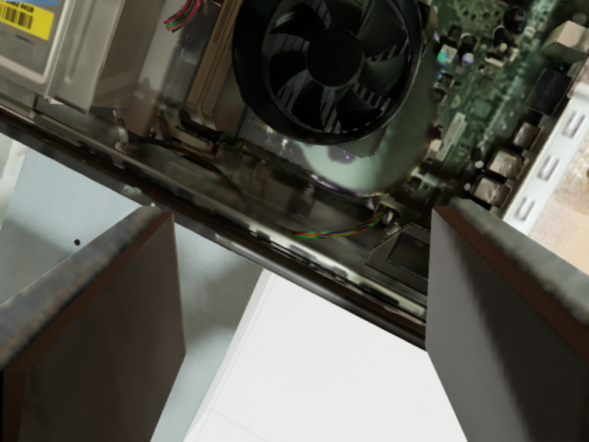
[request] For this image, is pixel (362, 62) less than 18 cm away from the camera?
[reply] No
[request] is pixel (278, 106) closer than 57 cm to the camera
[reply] Yes
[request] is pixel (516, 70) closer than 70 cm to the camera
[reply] Yes
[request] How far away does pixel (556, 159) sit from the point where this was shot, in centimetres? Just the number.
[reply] 23.5
